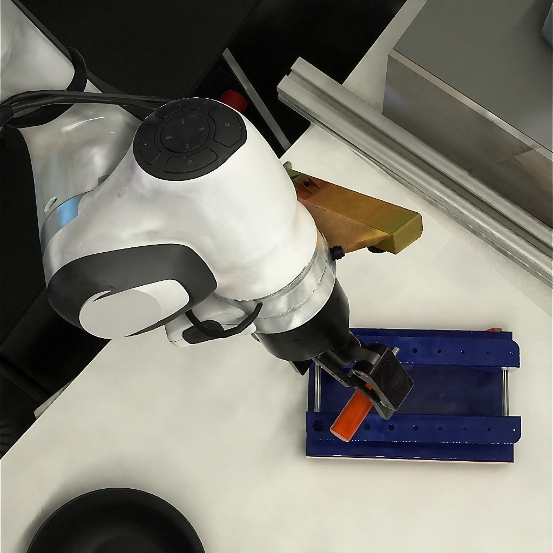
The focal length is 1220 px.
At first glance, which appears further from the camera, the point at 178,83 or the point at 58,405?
the point at 178,83

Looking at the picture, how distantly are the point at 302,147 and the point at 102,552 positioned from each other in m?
0.44

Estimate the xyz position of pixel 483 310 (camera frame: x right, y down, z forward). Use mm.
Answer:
(199, 33, 1174)

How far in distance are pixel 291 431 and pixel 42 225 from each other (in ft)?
1.38

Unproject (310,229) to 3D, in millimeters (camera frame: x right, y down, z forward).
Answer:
(24, -32, 839)

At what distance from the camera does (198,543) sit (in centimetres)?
107.9

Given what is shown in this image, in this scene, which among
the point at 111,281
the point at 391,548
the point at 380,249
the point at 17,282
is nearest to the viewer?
the point at 111,281

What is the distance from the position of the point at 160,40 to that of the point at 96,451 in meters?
0.43

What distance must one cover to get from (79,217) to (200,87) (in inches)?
51.43

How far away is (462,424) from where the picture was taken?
1.07 metres

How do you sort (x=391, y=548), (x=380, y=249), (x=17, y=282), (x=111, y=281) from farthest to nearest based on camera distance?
(x=17, y=282) > (x=391, y=548) > (x=380, y=249) > (x=111, y=281)

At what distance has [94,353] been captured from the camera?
1833mm

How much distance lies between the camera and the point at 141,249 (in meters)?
0.78

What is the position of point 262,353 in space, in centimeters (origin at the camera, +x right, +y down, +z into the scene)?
(-1.4, 7.5, 117.8)

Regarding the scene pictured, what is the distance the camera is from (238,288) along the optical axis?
0.83m

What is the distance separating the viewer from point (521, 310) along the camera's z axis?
1172mm

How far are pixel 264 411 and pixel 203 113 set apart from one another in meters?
0.47

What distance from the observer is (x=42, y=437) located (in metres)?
1.16

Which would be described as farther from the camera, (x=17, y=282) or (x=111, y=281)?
(x=17, y=282)

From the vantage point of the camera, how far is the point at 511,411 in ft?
3.79

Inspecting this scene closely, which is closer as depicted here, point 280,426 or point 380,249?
point 380,249

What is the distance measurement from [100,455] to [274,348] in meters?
0.33

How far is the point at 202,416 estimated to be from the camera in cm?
116.9
